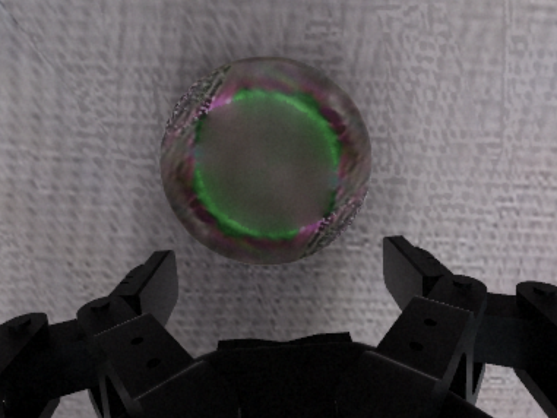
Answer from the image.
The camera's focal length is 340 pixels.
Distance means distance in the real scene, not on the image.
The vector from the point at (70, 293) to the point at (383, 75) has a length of 0.23 meters.
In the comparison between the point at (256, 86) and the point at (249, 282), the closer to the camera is the point at (256, 86).
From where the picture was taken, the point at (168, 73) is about 0.18 meters away.
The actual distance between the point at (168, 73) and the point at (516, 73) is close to 0.19 meters.
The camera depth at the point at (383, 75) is 0.18 meters.
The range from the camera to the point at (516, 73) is 0.18 meters.
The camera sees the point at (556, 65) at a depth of 0.18 meters.
